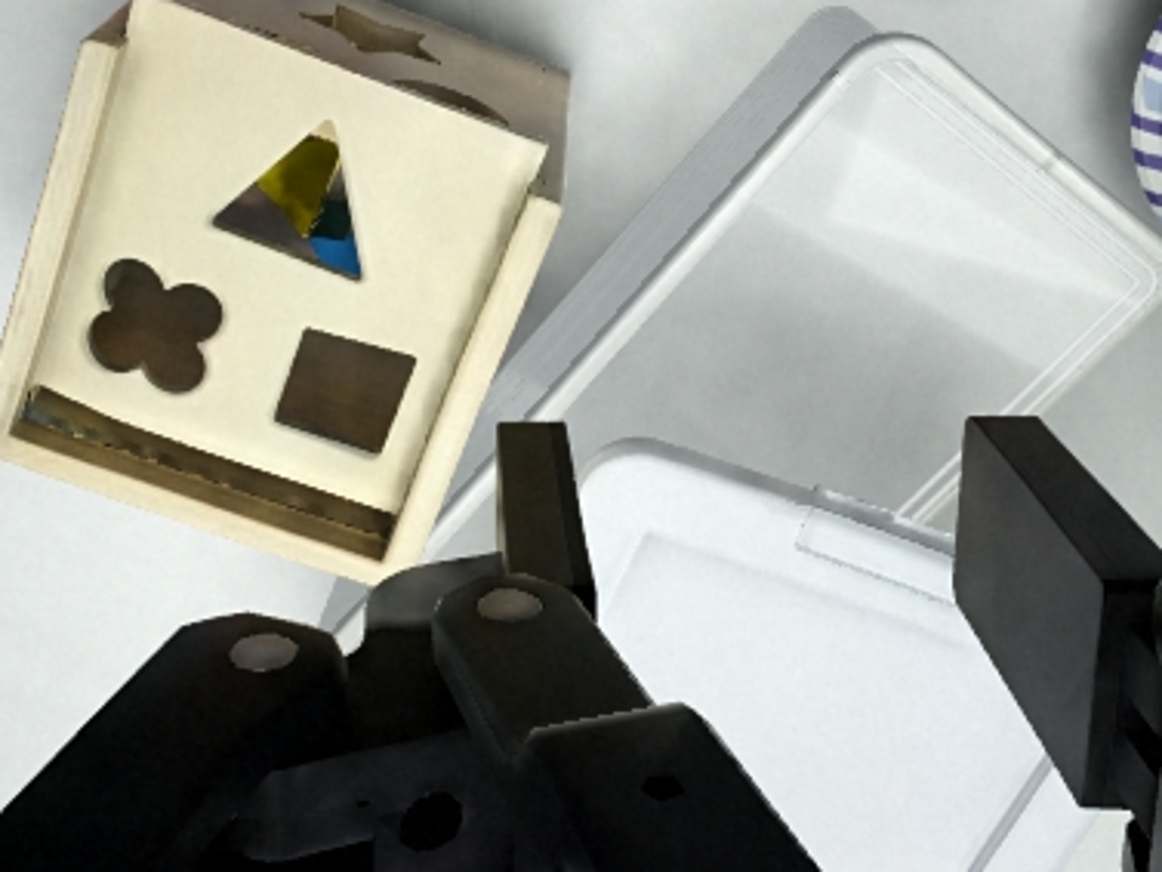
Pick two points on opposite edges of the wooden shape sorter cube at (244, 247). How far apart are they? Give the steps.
Physical size ~ 13.8 cm
Endpoints: (46, 179), (508, 339)
Size in the image = sqrt((508 - 46)**2 + (339 - 179)**2) = 489 px
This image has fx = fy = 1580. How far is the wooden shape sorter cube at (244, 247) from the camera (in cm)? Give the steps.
Distance = focal length * physical size / size in the image = 1580 * 13.8 / 489 = 44.6 cm
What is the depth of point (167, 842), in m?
0.095
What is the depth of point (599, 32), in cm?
56.0
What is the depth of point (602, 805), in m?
0.090
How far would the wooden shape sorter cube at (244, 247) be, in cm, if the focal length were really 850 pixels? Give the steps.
Distance = focal length * physical size / size in the image = 850 * 13.8 / 489 = 24.0 cm
